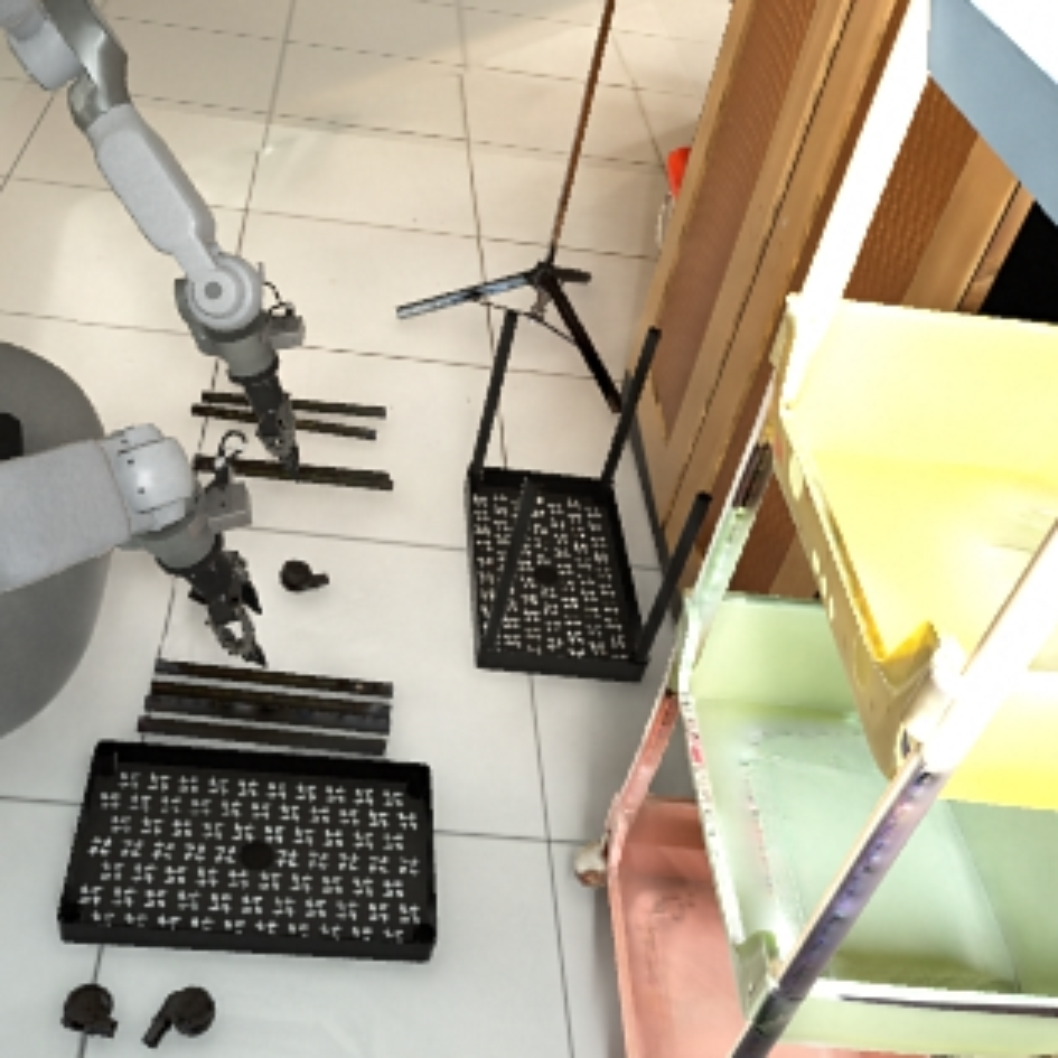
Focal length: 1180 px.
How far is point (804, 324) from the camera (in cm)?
76.0
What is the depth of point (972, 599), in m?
0.735
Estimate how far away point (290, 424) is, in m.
1.618
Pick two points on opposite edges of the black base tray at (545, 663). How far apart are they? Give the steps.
Actual size ≈ 22.6 cm
Edge pixels: (470, 579), (631, 569)
Size in the image = √((631 - 470)² + (579 - 569)²) = 161 px
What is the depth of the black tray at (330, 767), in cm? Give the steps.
Actual size ≈ 37.5 cm
Edge pixels: (74, 840), (436, 866)
Size in the image = √((436 - 74)² + (866 - 840)²) = 363 px
Distance from the camera = focal length × actual size / size in the image = 1180 × 37.5 / 363 = 121.9 cm
